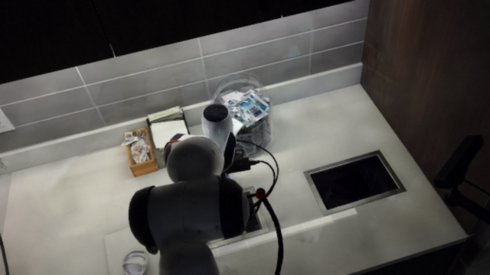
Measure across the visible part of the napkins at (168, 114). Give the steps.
Physical size ≈ 12.7 cm
Opposite edges: (148, 119), (182, 112)
Apparent size = √((182 - 148)² + (119 - 112)²) = 35 px
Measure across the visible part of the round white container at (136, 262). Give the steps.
Physical size ≈ 7.5 cm
Opposite edges: (123, 262), (147, 262)
Apparent size = 147 - 123 = 24 px
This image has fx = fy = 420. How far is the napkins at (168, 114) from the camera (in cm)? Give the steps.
Distance = focal length × physical size / apparent size = 420 × 12.7 / 35 = 152.4 cm
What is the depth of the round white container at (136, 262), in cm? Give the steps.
Distance = focal length × physical size / apparent size = 420 × 7.5 / 24 = 131.2 cm
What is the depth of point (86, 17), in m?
0.913
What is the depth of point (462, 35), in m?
1.047
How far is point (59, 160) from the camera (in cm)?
161.9
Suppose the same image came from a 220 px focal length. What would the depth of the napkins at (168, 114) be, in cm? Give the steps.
Distance = focal length × physical size / apparent size = 220 × 12.7 / 35 = 79.8 cm
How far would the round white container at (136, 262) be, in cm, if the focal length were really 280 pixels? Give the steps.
Distance = focal length × physical size / apparent size = 280 × 7.5 / 24 = 87.5 cm
